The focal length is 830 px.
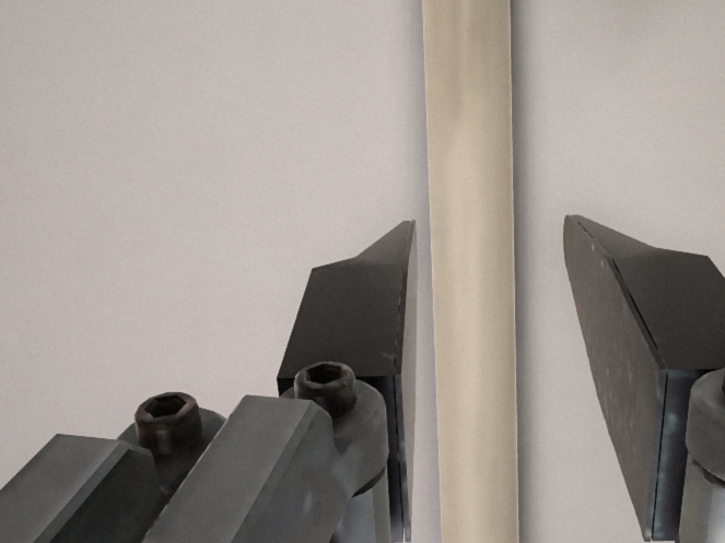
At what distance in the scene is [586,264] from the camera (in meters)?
0.113

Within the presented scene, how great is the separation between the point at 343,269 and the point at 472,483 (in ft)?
0.246

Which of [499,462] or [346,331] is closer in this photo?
[346,331]

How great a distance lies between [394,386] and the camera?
8.0cm

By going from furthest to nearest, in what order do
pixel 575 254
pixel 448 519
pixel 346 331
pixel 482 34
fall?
pixel 448 519 > pixel 482 34 > pixel 575 254 > pixel 346 331

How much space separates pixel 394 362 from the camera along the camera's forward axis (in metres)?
0.081

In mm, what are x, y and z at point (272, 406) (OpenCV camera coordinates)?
(-6, 10, 60)

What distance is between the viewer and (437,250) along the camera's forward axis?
155mm

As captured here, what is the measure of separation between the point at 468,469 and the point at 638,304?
0.263 feet

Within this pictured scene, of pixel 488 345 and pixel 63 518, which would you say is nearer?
pixel 63 518

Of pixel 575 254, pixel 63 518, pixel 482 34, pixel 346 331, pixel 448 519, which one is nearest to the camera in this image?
pixel 63 518

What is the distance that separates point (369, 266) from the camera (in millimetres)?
102

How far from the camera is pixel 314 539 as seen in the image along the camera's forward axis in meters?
0.061

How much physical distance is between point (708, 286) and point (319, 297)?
43mm

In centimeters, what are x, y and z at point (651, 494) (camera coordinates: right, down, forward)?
(2.9, 2.2, 8.2)

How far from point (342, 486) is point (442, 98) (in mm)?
95

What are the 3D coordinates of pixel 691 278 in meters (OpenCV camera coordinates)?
(0.037, 0.001, 0.093)

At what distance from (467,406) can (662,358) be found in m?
0.082

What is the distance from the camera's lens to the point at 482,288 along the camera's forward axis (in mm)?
152

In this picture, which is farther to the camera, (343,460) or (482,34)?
(482,34)

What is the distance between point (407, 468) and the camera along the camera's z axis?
8.4cm

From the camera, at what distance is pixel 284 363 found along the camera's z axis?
0.269 ft

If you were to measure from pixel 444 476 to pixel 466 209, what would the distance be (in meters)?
0.054
